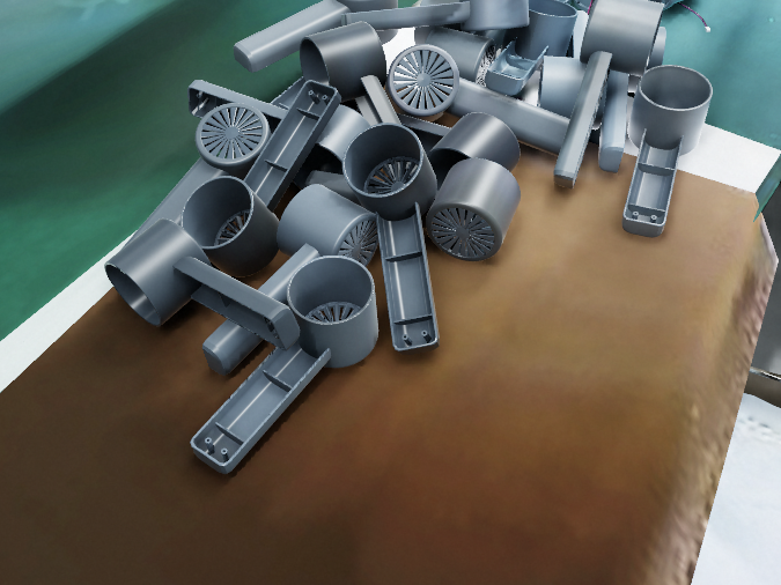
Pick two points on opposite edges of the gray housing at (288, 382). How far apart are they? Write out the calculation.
Real size ≈ 15.8 cm
Opposite edges: (242, 458), (362, 264)
Apparent size = √((362 − 242)² + (458 − 264)²) = 228 px
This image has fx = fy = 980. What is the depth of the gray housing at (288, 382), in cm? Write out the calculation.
Depth = focal length × real size / apparent size = 980 × 15.8 / 228 = 67.9 cm
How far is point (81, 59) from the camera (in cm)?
100.4
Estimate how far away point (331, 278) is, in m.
0.713
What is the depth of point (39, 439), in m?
0.668
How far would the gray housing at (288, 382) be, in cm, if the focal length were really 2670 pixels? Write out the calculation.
Depth = focal length × real size / apparent size = 2670 × 15.8 / 228 = 185.0 cm
